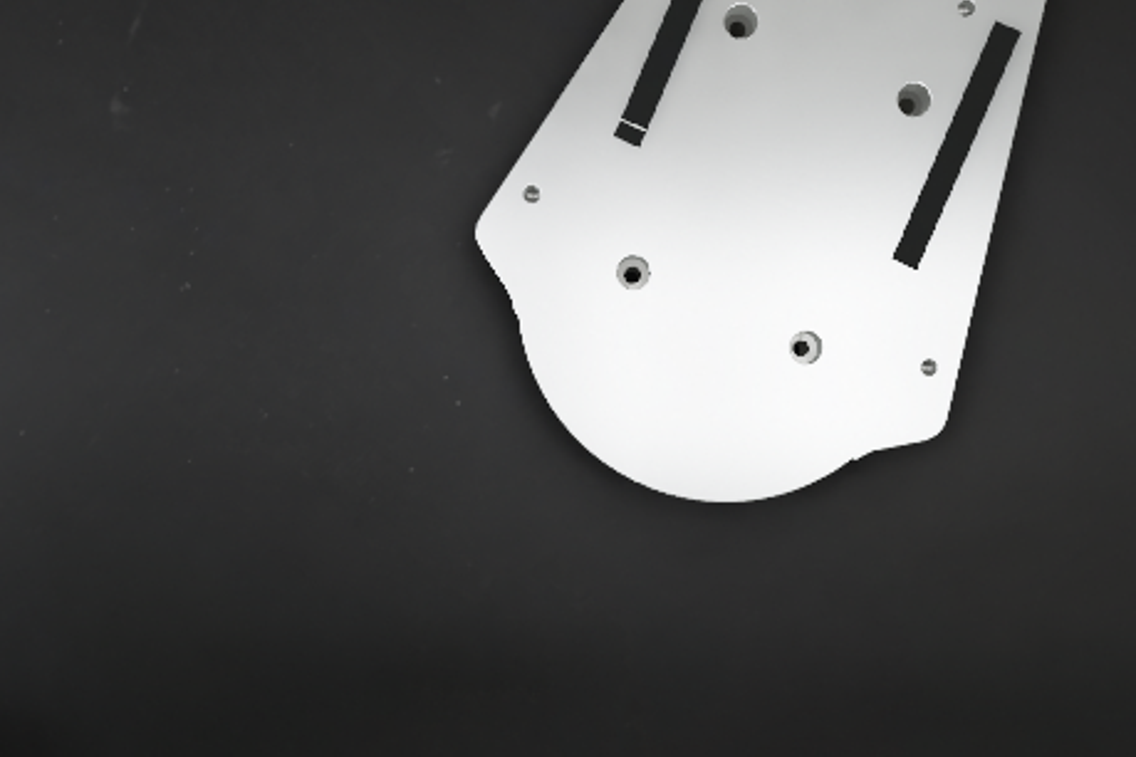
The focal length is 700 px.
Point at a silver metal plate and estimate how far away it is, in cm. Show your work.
Location: (889, 85)
Endpoints: (568, 84), (999, 196)
Size in pixels = √((999 − 568)² + (196 − 84)²) = 445 px
Physical size ≈ 16.6 cm
Depth = focal length × physical size / size in pixels = 700 × 16.6 / 445 = 26.1 cm
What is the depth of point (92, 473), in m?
0.277
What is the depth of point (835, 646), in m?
0.285
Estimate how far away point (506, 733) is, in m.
0.284
